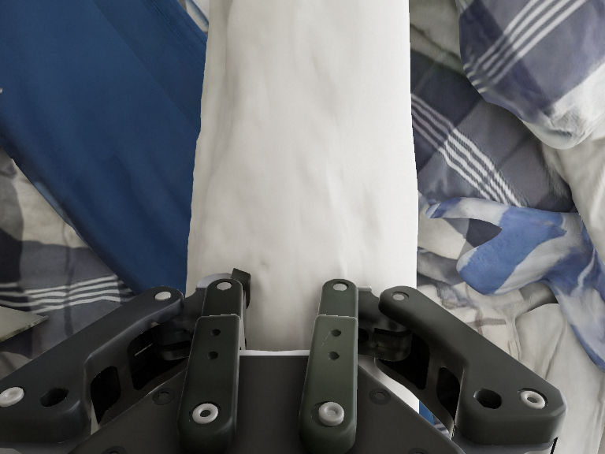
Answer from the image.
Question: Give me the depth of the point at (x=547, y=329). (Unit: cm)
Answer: 66.9

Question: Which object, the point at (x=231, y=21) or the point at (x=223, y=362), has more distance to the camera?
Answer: point at (x=231, y=21)

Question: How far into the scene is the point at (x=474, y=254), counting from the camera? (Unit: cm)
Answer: 62.8

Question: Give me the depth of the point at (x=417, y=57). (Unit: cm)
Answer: 61.1

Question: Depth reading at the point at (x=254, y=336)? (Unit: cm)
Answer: 15.5

